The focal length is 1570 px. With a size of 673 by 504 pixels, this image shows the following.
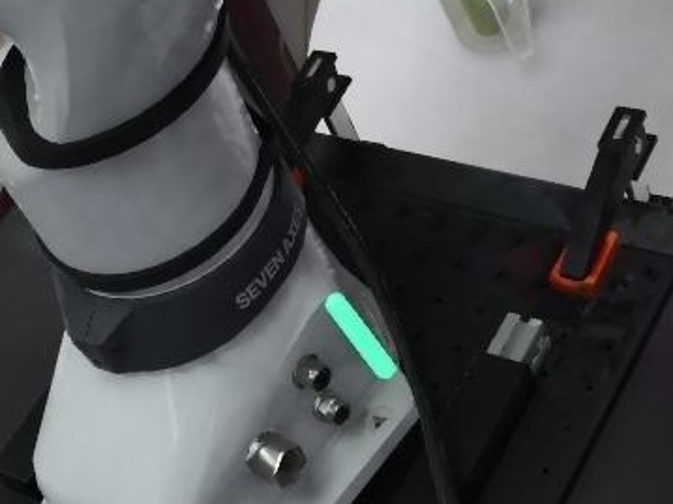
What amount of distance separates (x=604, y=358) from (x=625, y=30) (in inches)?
23.46

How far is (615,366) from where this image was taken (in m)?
0.802

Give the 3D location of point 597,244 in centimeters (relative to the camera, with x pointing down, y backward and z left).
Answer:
(-0.4, -83.7, -13.8)

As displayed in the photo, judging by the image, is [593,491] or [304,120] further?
[304,120]

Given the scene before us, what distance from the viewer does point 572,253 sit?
2.743ft

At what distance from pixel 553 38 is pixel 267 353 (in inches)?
28.08

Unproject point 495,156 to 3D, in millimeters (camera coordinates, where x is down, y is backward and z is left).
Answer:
(-78, -1295, -131)

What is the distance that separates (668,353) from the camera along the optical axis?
2.648 ft

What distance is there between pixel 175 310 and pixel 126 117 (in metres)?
0.115

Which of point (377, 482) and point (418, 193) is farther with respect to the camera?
point (418, 193)

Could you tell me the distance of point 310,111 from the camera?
95.6 centimetres

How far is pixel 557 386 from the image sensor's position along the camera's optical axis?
0.805m

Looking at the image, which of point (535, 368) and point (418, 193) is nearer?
point (535, 368)

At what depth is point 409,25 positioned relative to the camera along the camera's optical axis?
4.710 feet

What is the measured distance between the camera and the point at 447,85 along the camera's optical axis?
53.88 inches

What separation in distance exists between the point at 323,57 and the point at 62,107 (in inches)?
15.20

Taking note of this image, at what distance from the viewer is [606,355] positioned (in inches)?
31.80

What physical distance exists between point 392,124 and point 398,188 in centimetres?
42.3

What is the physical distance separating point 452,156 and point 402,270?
43.8cm

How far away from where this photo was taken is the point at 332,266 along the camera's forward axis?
2.497 feet

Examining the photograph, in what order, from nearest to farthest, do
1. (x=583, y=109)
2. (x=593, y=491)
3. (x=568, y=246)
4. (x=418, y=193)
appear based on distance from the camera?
(x=593, y=491) < (x=568, y=246) < (x=418, y=193) < (x=583, y=109)

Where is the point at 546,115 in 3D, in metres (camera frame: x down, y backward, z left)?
(-0.113, -1.307, -0.174)

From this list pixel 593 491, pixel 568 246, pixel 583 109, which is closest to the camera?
pixel 593 491
